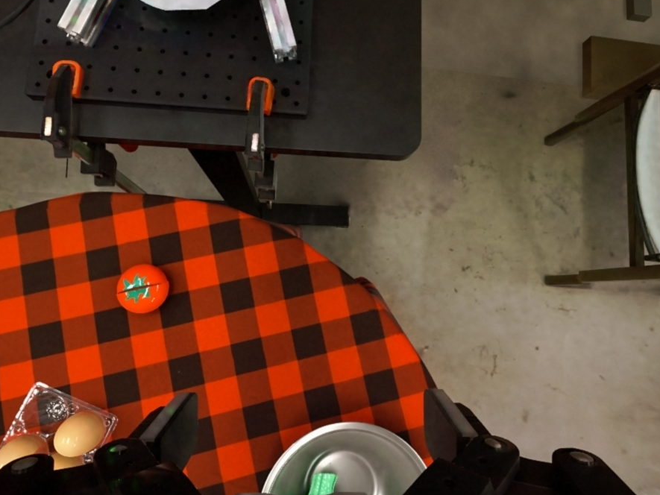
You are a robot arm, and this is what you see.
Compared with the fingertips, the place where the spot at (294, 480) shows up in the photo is lower.
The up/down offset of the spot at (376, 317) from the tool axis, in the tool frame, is 1.8 inches down.
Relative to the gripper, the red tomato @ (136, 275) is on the left.
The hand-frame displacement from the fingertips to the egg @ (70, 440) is 10.3 inches left, 6.0 inches down and 10.1 inches forward.
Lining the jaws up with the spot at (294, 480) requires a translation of 1.1 inches left and 9.2 inches down.
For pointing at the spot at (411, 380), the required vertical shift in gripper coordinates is down.
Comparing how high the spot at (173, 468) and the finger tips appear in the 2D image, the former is lower.
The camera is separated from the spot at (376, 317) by 21.0 inches.
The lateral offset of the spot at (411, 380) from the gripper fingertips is 4.9 inches right.
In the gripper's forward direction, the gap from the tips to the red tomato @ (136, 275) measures 12.3 inches.
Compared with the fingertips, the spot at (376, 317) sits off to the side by 3.1 inches right.
